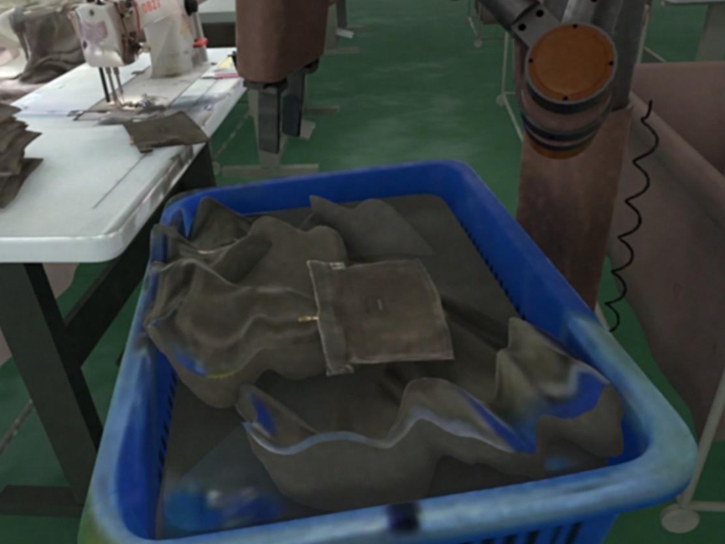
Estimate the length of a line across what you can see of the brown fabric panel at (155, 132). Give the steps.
True size ≈ 13.0 cm
Opposite edges: (129, 137), (198, 125)
Size in pixels = √((198 - 129)² + (137 - 125)²) = 70 px
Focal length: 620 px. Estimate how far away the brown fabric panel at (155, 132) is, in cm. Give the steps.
Depth = focal length · true size / size in pixels = 620 · 13.0 / 70 = 115.1 cm
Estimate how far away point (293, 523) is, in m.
0.47
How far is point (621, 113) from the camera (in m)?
1.01
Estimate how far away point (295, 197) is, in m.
1.04
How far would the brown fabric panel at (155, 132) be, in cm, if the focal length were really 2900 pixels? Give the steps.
Depth = focal length · true size / size in pixels = 2900 · 13.0 / 70 = 538.6 cm
